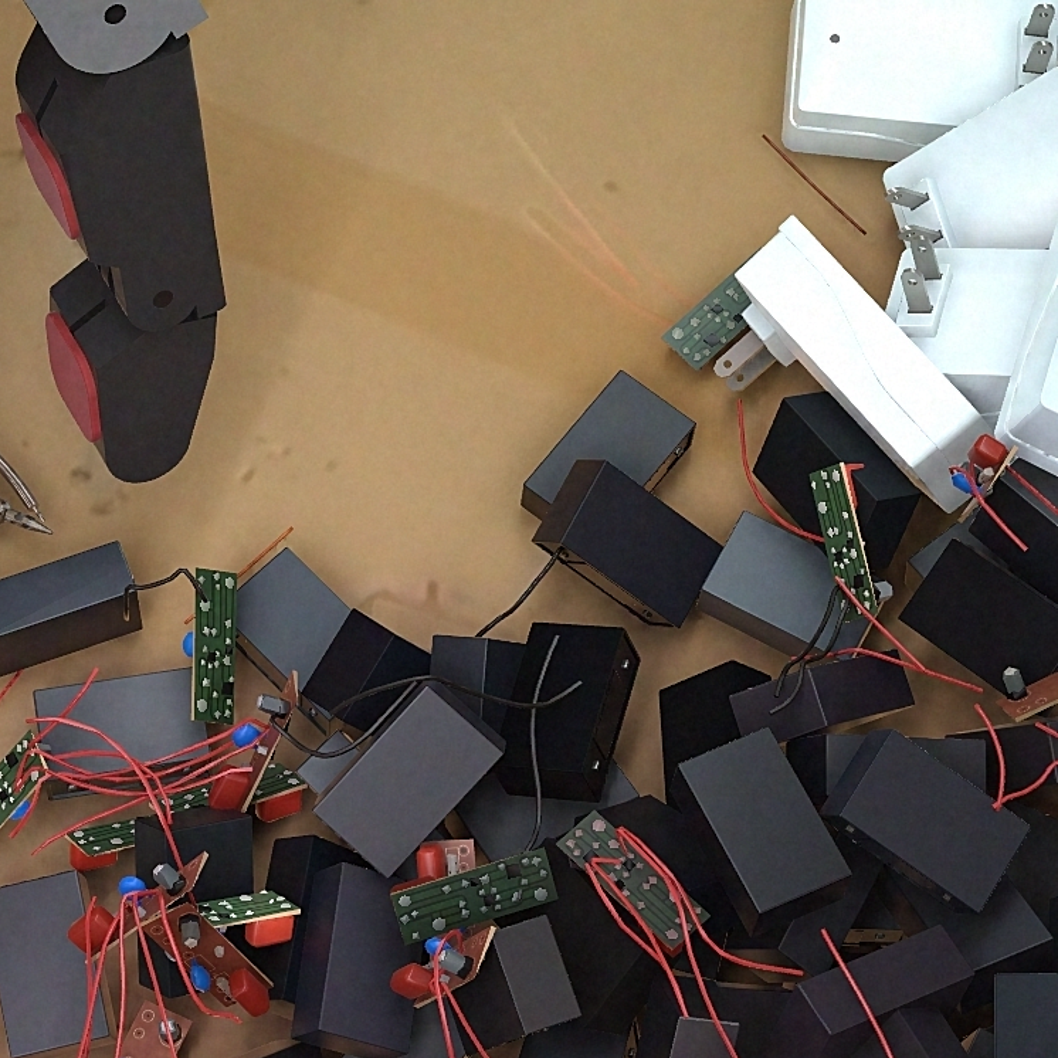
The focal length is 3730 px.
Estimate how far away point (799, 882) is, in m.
0.98
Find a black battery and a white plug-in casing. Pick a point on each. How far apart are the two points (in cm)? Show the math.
Black battery: pixel (33, 633), depth ~ 106.4 cm
White plug-in casing: pixel (909, 413), depth ~ 104.9 cm
Difference in the image plane ~ 25.5 cm
Depth difference = 106.4 - 104.9 = 1.5 cm
Distance = sqrt(difference in the image plane**2 + depth difference**2) = sqrt(25.5**2 + 1.5**2) = 25.5 cm
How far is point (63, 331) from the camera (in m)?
1.02
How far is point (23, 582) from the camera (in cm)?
106.4
